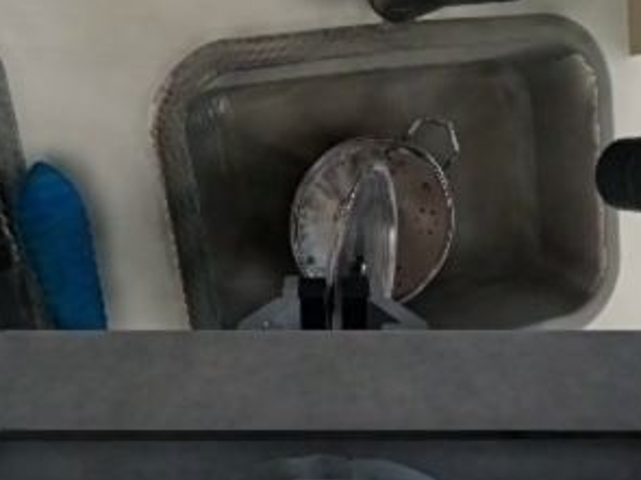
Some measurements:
For point (x=531, y=81) versus the blue handled metal utensil located at (x=68, y=274), the deeper object is point (x=531, y=81).
Point (x=446, y=118) and point (x=224, y=407) differ in depth, and the closer of them is point (x=224, y=407).
Between point (x=68, y=431) and point (x=137, y=72), the one closer to the camera is point (x=68, y=431).
The estimated distance from point (x=303, y=405) to the blue handled metal utensil located at (x=68, y=274) is 13.6 cm.
Point (x=303, y=405) is at a depth of 12.6 cm.
From where the picture was taken, point (x=135, y=474) is about 11.3 cm away.
